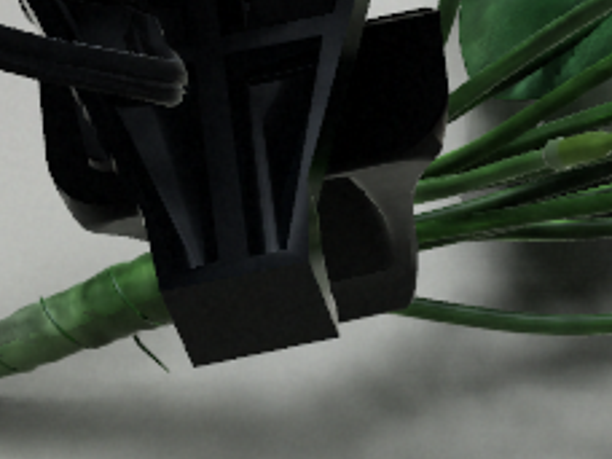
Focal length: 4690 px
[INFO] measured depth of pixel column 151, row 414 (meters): 0.758
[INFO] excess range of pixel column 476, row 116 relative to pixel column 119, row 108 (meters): 0.162
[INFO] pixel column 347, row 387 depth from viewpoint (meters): 0.753
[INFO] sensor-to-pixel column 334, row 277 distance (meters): 0.681
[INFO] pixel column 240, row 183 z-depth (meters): 0.601
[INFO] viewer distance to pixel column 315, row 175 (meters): 0.603
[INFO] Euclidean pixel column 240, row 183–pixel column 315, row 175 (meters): 0.010
